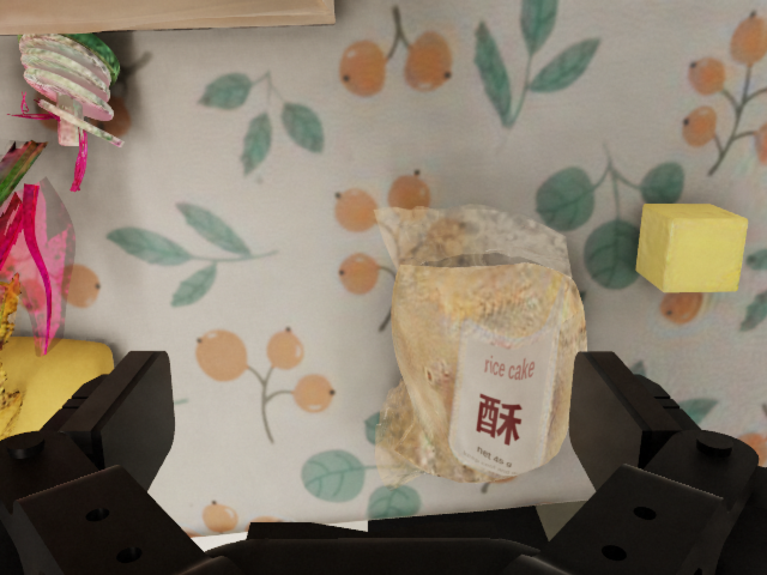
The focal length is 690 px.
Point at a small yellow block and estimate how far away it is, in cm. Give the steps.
Position in the image: (704, 243)
Endpoints: (639, 247), (744, 247)
Apparent size = 744 - 639 = 105 px
Real size ≈ 4.6 cm
Distance = focal length · real size / apparent size = 690 · 4.6 / 105 = 30.2 cm
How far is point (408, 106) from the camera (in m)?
0.315
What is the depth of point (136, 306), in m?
0.341
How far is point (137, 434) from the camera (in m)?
0.125
